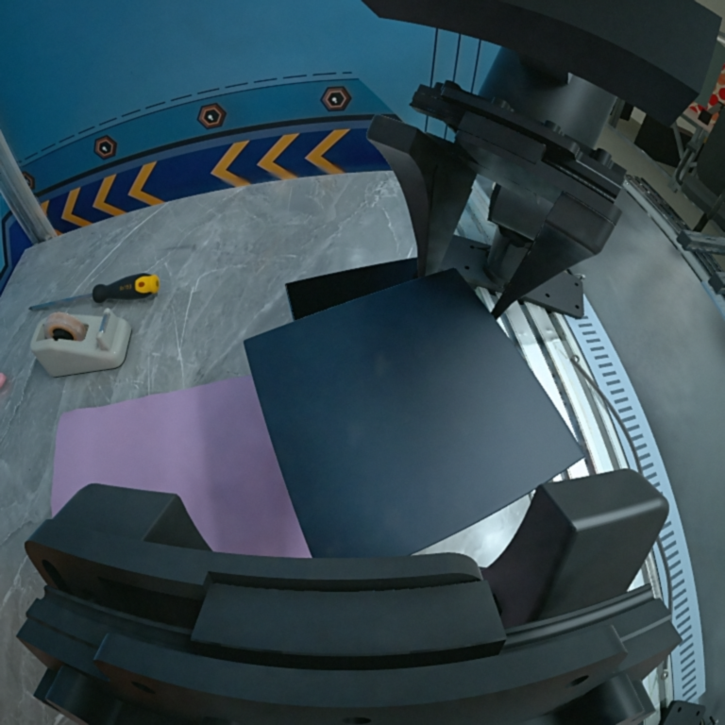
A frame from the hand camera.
Prompt: Measure the straight-line distance from the white tape dispenser at (75, 344) to the dark blue box lid at (360, 435). Roughly is fine.
Response: 33 cm

Prompt: Which of the spot at (431, 465) or the spot at (275, 287) is the shorter distance from the camera?
Response: The spot at (431, 465)

Prompt: So how far away from us is the white tape dispenser at (75, 344) in this picture? Roughly is fine.
Response: 30 cm

Prompt: Compute the depth of the dark blue box lid at (360, 435) in camera coordinates. Roughly is fine.
Response: 16 cm

Prompt: At what distance from the camera does the spot at (365, 164) appear? Roughly is fine.
Response: 58 cm

